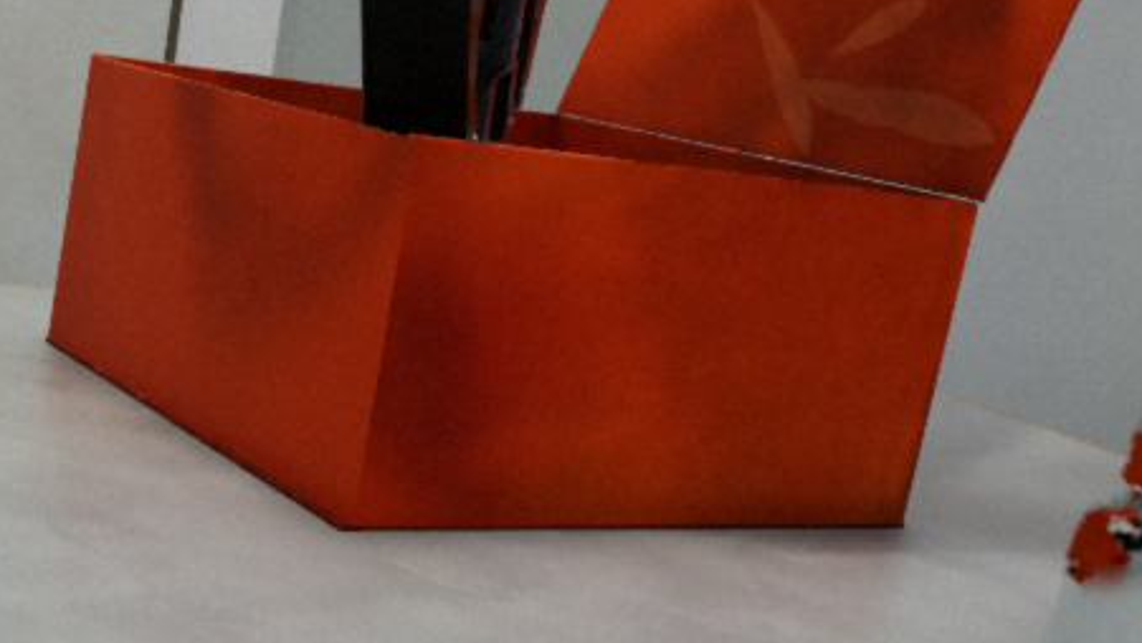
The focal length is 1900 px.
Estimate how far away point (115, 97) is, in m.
0.610
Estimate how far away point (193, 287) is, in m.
0.557
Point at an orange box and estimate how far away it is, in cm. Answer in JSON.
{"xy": [467, 348], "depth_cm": 47.8}
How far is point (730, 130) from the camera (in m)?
0.646
